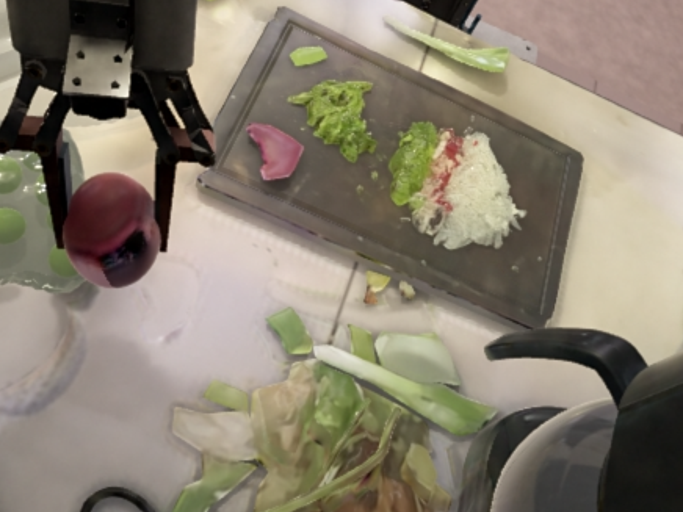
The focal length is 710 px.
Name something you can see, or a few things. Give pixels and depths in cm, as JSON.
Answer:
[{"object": "purplish-red round produce", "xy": [113, 207], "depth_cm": 40.4}, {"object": "dark cutting board", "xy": [354, 229], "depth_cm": 57.3}, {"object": "green leaf scrap", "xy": [209, 486], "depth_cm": 46.6}]

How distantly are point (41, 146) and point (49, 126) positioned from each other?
14 millimetres

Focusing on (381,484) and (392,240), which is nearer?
(381,484)

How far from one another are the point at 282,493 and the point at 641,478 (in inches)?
9.61

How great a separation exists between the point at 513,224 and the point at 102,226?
356 mm

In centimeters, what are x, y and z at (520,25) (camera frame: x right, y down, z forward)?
(54.2, -69.3, 210.3)

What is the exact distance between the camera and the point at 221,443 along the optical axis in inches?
18.91

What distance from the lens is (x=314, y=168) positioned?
0.58 m

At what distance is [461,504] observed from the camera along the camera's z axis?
498 millimetres

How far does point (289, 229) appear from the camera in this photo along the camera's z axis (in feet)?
1.85

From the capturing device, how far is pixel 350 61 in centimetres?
64.6

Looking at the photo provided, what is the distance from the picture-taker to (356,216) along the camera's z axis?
57.6 centimetres

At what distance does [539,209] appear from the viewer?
634 millimetres

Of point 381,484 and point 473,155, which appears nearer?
point 381,484

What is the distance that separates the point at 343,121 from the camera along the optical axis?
59.9cm

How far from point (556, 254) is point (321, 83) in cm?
25.7

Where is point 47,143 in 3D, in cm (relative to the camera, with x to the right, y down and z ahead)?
(-15.1, -5.8, 37.7)

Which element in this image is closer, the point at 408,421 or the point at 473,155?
the point at 408,421
